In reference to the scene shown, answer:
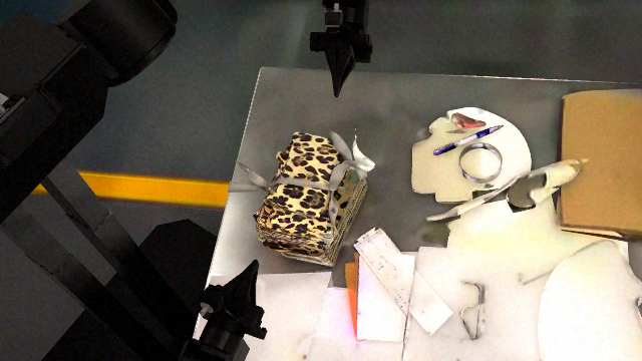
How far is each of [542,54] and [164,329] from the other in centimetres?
151.6

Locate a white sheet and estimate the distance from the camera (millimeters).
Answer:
[378,290], 1312 millimeters

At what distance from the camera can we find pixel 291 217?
1.242 metres

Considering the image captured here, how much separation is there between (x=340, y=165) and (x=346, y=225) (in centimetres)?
13.6

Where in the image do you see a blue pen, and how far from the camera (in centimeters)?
[443,150], 142.7 centimeters

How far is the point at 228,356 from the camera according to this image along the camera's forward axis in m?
1.005

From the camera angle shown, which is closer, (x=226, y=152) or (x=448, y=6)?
(x=226, y=152)

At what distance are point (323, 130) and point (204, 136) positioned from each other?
102.2 centimetres

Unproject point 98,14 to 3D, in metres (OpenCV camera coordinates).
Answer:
(-0.266, -0.199, 0.877)

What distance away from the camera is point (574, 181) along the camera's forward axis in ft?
4.473

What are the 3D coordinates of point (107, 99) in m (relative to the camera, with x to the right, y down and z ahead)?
(-0.754, -0.286, 2.590)

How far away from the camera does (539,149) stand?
1.426m

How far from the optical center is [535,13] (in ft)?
8.367

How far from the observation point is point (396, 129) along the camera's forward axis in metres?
1.492

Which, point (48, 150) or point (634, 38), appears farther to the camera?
point (634, 38)

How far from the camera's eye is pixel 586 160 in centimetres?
138.1

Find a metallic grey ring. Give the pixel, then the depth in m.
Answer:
[487,145], 1.415 m

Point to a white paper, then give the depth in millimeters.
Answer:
(438, 312), 1279 millimeters

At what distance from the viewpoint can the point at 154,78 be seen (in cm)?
261.3

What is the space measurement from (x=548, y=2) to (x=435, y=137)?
1361mm
